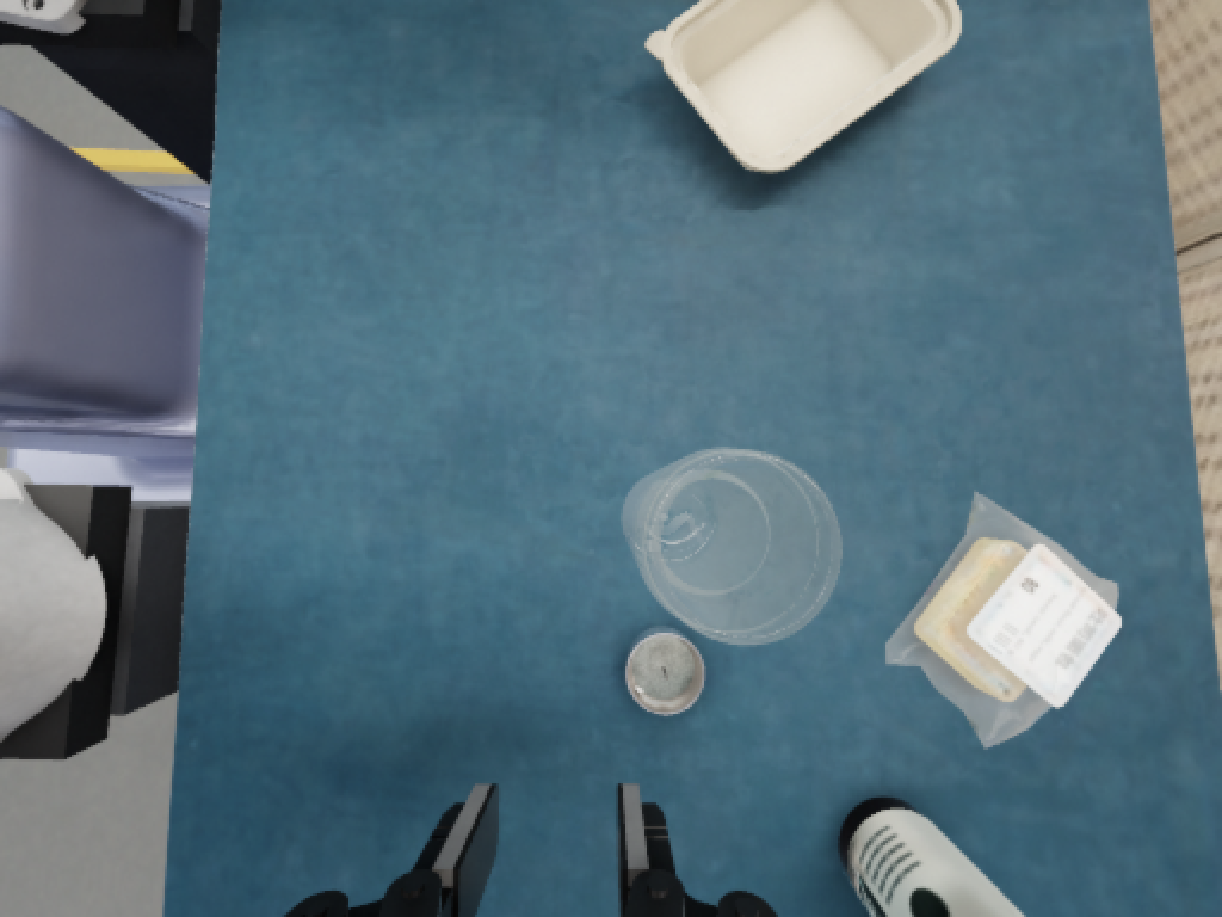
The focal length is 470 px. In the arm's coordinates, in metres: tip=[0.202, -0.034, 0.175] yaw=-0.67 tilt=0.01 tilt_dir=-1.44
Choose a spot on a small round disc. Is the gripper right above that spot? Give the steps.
Small round disc: pixel (662, 650)
Going straight down, the gripper lands at: (584, 641)
Offset right in the image: about 0.052 m
Offset up in the image: about -0.003 m
Image right, in the arm's axes = (cos(yaw), sin(yaw)) = (cos(-0.67), sin(-0.67)) = (0.784, -0.621)
Image up, in the arm's axes = (-sin(yaw), cos(yaw)) = (0.621, 0.784)
Move = offset right * image right + offset up * image up = 0.052 * (0.784, -0.621) + (-0.003) * (0.621, 0.784) = (0.039, -0.035) m
New position = tip + move = (0.202, -0.034) + (0.039, -0.035) = (0.241, -0.069) m
Distance to move = sqrt(0.039^2 + (-0.035)^2) = 0.052 m
Lined up (within 0.02 m)? 0.052 >= 0.02, so no
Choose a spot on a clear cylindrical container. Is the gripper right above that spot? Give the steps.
Clear cylindrical container: pixel (710, 545)
Going straight down, the gripper lands at: (584, 641)
Offset right in the image: about 0.081 m
Offset up in the image: about 0.068 m
Image right, in the arm's axes = (cos(yaw), sin(yaw)) = (cos(-0.67), sin(-0.67)) = (0.784, -0.621)
Image up, in the arm's axes = (-sin(yaw), cos(yaw)) = (0.621, 0.784)
Move = offset right * image right + offset up * image up = 0.081 * (0.784, -0.621) + 0.068 * (0.621, 0.784) = (0.106, 0.003) m
New position = tip + move = (0.202, -0.034) + (0.106, 0.003) = (0.308, -0.031) m
Distance to move = sqrt(0.106^2 + 0.003^2) = 0.106 m
Lined up (within 0.02 m)? 0.106 >= 0.02, so no
